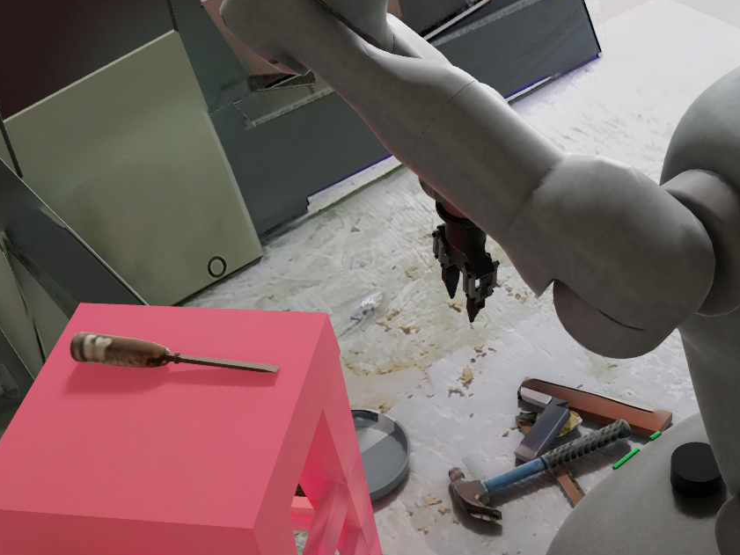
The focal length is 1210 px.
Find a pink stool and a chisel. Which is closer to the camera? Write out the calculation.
Pink stool: pixel (157, 492), depth ≈ 117.9 cm
Chisel: pixel (155, 354), depth ≈ 130.0 cm
Comparison: 117.9 < 130.0
Answer: pink stool
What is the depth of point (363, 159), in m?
2.37
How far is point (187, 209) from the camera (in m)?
2.10
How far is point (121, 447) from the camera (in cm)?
123.1
